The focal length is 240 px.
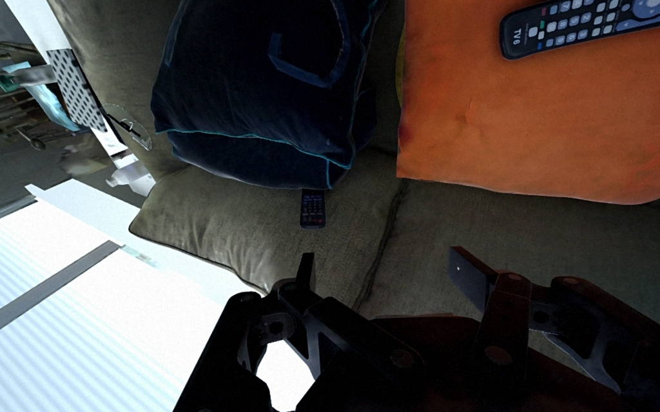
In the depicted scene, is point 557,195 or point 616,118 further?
point 557,195

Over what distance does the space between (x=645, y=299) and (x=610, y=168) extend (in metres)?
0.235

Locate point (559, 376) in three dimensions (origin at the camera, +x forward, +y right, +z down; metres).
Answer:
(0.064, 0.062, 0.046)

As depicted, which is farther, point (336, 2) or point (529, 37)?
point (336, 2)

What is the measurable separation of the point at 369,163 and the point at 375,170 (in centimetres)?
2.8

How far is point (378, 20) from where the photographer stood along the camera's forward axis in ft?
1.568

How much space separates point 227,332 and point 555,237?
55.3 centimetres

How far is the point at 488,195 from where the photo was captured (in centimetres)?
49.4

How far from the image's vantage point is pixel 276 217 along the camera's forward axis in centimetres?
53.9

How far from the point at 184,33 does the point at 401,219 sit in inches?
21.30

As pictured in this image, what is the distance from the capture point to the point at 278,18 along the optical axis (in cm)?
33.3

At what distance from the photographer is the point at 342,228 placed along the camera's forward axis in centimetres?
51.9

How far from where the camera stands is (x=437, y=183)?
550 mm

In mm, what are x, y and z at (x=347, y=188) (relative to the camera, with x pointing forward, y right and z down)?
(561, 40, -40)

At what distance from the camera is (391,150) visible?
2.135 ft

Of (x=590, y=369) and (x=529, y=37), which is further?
(x=529, y=37)

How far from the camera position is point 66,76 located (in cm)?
77.3

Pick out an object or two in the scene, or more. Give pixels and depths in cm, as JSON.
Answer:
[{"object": "remote", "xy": [309, 218], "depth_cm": 45.3}, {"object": "safety glasses", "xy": [143, 138], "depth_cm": 65.2}]
